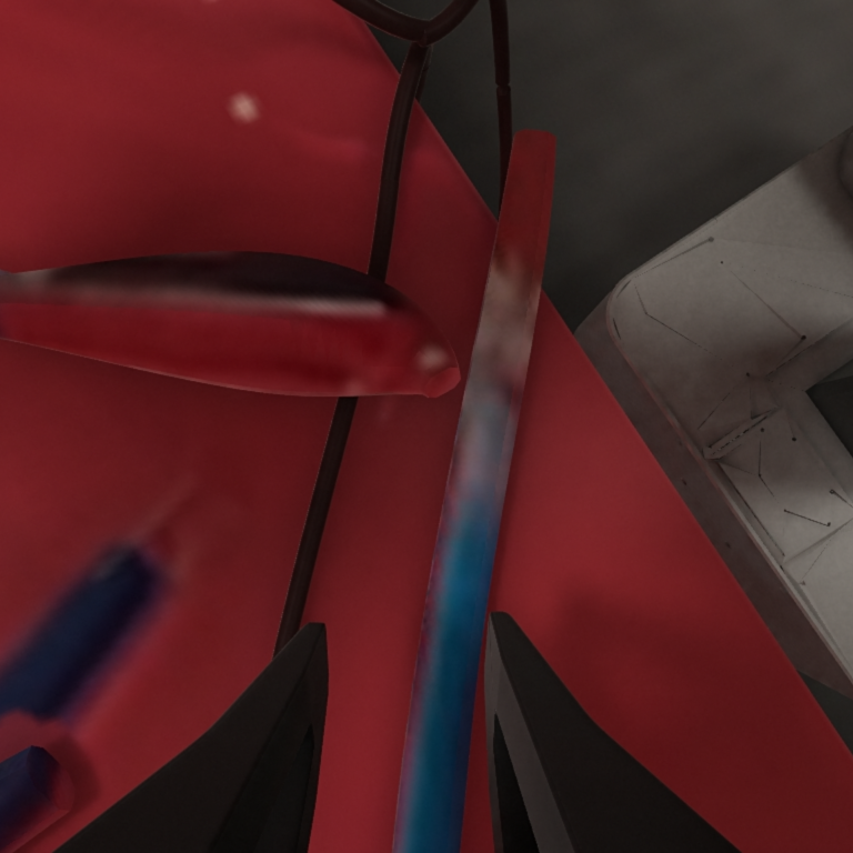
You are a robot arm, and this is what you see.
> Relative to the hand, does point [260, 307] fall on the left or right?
Left.
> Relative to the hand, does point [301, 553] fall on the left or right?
Left.
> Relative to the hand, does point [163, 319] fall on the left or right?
Left.
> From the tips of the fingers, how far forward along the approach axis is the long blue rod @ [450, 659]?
2.4 centimetres.
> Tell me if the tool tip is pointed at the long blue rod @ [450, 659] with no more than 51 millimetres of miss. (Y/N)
Y.
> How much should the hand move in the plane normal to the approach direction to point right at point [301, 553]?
2.4 centimetres to the left, then 1.0 centimetres down.
